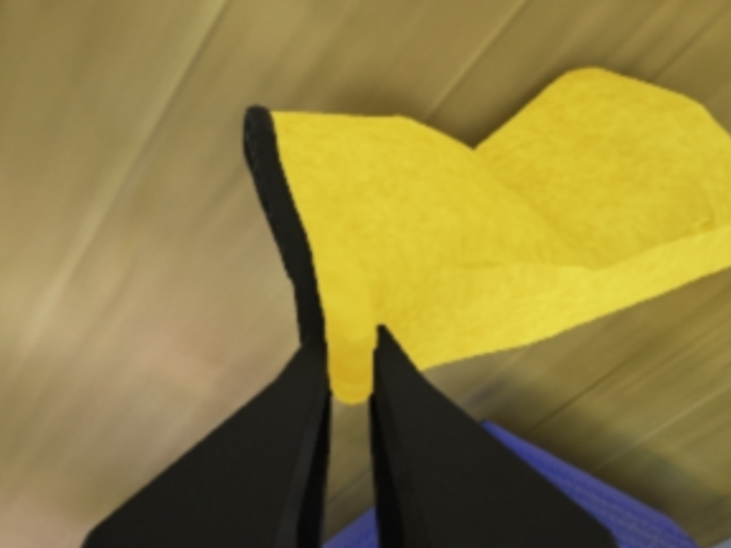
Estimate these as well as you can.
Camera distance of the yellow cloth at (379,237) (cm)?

Around 12.2 centimeters.

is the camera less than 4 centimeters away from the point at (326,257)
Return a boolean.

False

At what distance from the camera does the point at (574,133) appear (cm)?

Around 17.4 centimeters.

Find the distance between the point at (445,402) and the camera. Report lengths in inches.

Around 3.2 inches.

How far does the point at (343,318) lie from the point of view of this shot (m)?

Around 0.104 meters.

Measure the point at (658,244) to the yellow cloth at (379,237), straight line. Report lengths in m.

Around 0.082 meters.

